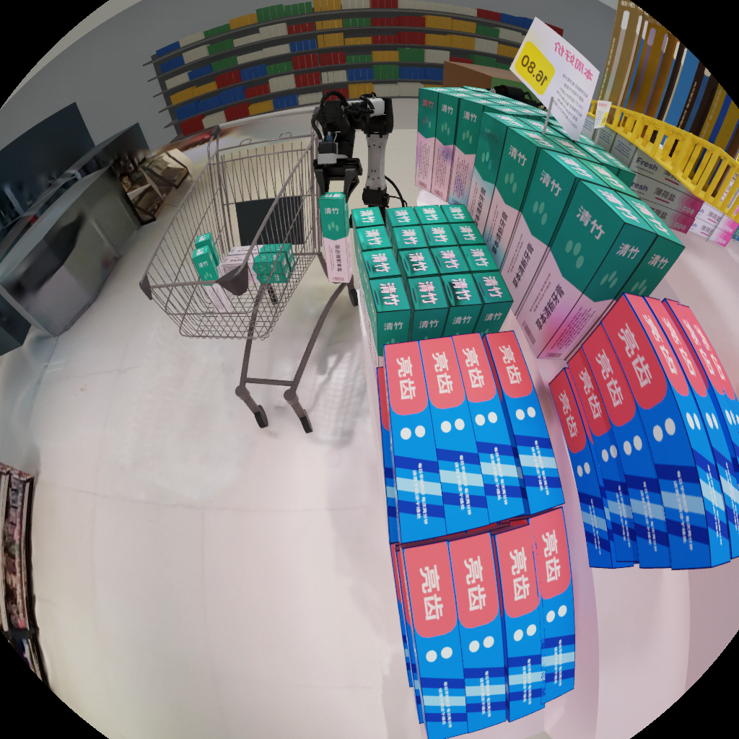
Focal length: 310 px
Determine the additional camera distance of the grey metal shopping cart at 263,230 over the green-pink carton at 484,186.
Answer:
24.8 inches
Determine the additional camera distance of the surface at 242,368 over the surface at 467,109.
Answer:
31.5 inches
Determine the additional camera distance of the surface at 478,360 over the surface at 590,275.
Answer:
3.9 inches
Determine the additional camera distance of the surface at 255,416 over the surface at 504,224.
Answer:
33.6 inches
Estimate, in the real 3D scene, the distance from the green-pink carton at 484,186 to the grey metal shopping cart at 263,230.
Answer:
34.3 inches
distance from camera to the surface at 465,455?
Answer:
11.2 inches
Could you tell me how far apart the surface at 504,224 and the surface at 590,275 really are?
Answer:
6.7 inches
